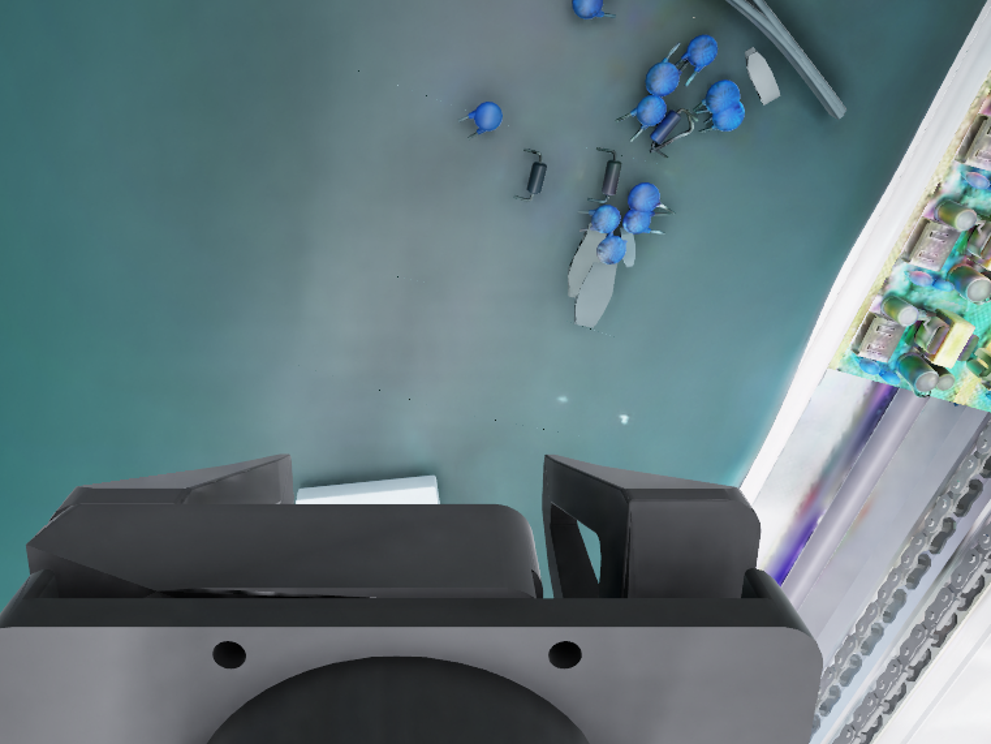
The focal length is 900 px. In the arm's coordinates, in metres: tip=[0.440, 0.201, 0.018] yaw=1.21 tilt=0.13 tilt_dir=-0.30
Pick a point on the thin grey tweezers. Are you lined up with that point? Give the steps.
Thin grey tweezers: pixel (835, 107)
Going straight down, the gripper lands at: (420, 359)
Error right in the image: about 0.105 m
Error up in the image: about 0.075 m
Image right, in the arm's axes = (cos(yaw), sin(yaw)) = (cos(1.21), sin(1.21)) = (0.353, 0.936)
Image up, in the arm's axes = (-sin(yaw), cos(yaw)) = (-0.936, 0.353)
Move = error right * image right + error up * image up = 0.105 * (0.353, 0.936) + 0.075 * (-0.936, 0.353) = (-0.033, 0.125) m
New position = tip + move = (0.440, 0.201) + (-0.033, 0.125) = (0.407, 0.326) m
Length of the move = sqrt((-0.033)^2 + 0.125^2) = 0.129 m
Lined up (within 0.02 m)? 0.129 >= 0.02, so no
